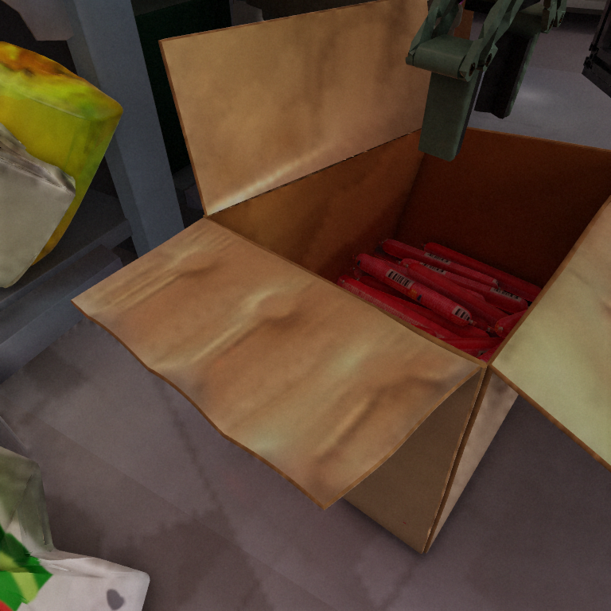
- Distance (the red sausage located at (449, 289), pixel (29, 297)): 0.407 meters
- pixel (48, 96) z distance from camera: 0.370 meters
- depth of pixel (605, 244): 0.296 meters
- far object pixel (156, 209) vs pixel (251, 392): Pixel (156, 209)
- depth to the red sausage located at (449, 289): 0.456 meters
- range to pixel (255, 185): 0.350 meters
